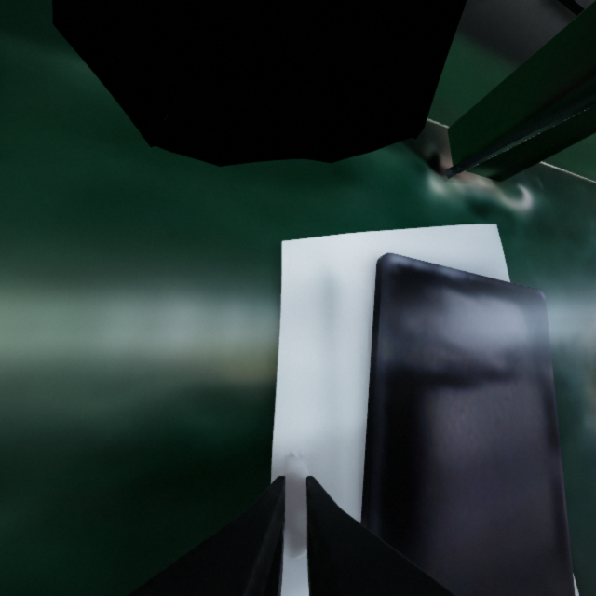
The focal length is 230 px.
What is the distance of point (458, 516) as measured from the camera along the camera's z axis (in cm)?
12.1

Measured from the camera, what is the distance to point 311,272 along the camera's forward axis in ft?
0.400

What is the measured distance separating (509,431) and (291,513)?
146 millimetres

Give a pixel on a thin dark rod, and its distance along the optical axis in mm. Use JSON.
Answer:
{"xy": [581, 107], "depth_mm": 121}

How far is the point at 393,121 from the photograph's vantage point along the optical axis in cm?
1.5

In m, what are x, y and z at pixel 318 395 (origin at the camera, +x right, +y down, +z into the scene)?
(0.010, 0.046, 0.111)

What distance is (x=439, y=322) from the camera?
138 millimetres

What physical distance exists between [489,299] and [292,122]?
0.191 metres

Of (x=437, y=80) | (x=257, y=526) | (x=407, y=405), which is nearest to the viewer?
(x=437, y=80)

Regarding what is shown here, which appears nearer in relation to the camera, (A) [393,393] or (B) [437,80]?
(B) [437,80]

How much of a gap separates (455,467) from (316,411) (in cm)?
8.7

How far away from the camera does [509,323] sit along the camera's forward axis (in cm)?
16.1

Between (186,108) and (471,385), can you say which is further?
(471,385)

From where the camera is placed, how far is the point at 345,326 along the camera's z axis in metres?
0.125

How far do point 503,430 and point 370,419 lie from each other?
0.096 m

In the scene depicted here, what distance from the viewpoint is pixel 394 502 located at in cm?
11.0

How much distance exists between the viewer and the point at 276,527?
62mm

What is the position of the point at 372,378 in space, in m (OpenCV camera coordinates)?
(0.038, 0.041, 0.119)
